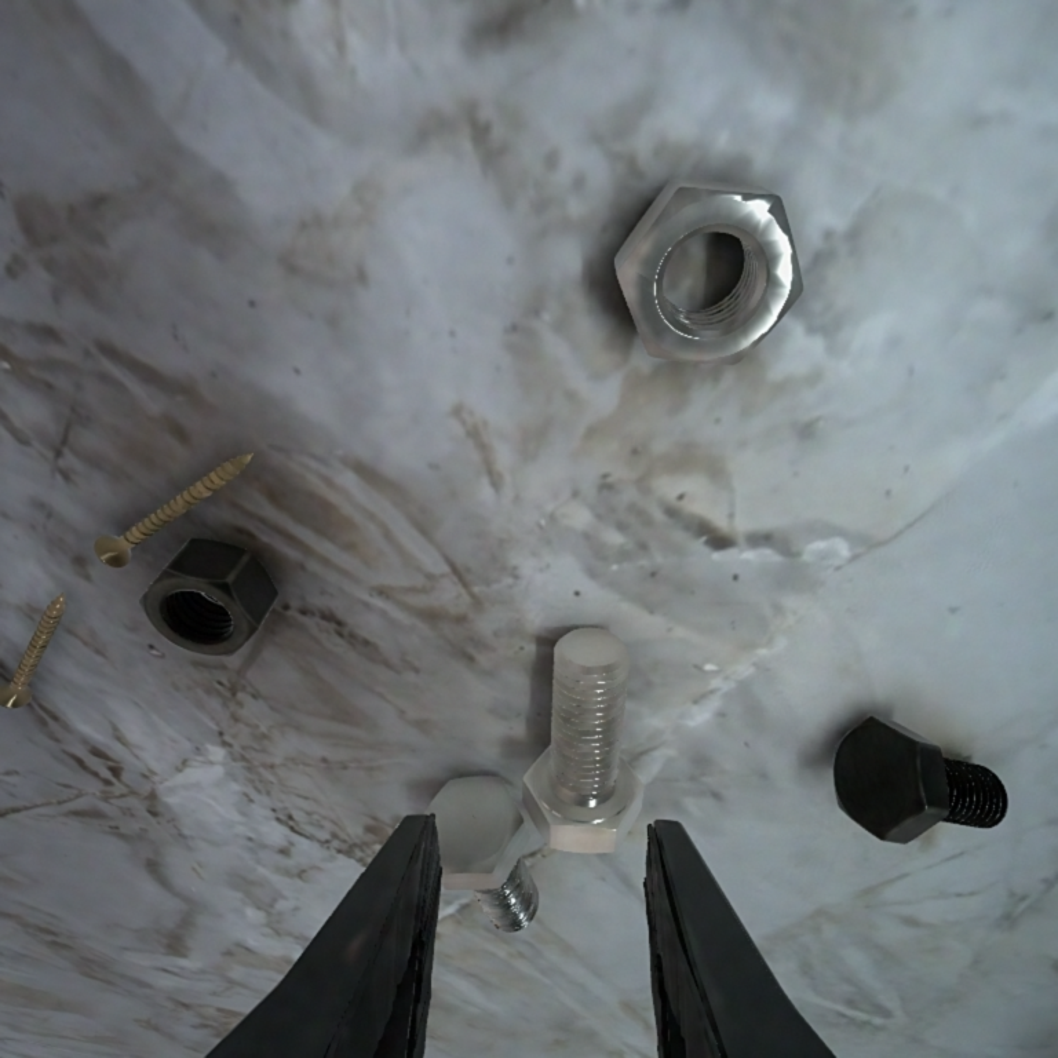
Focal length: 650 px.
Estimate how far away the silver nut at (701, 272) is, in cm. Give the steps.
Physical size: about 2.4 cm
Endpoints: (616, 272), (800, 272)
Size in the image = 800 - 616 = 184 px
Depth = focal length * physical size / size in the image = 650 * 2.4 / 184 = 8.5 cm
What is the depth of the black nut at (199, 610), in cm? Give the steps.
Physical size: about 2.4 cm
Endpoints: (171, 643), (251, 552)
Size in the image = sqrt((251 - 171)^2 + (643 - 552)^2) = 121 px
Depth = focal length * physical size / size in the image = 650 * 2.4 / 121 = 12.9 cm
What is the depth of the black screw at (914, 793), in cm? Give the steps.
Physical size: about 2.2 cm
Endpoints: (890, 842), (938, 746)
Size in the image = sqrt((938 - 890)^2 + (842 - 746)^2) = 107 px
Depth = focal length * physical size / size in the image = 650 * 2.2 / 107 = 13.4 cm
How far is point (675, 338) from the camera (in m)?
0.091
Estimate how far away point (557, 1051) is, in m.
0.270
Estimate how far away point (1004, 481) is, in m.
0.113
